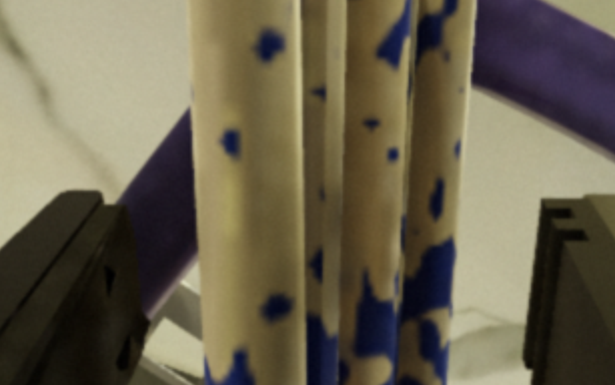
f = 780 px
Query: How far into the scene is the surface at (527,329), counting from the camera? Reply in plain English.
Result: From the lens, the surface at (527,329) is about 68 mm away.
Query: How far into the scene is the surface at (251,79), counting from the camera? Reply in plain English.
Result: From the lens, the surface at (251,79) is about 48 mm away.
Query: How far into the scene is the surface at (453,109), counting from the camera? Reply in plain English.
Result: From the lens, the surface at (453,109) is about 75 mm away.
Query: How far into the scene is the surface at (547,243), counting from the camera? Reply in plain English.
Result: From the lens, the surface at (547,243) is about 63 mm away.
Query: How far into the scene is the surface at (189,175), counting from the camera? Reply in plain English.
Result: From the lens, the surface at (189,175) is about 106 mm away.
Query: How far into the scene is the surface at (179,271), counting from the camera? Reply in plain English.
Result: From the lens, the surface at (179,271) is about 110 mm away.
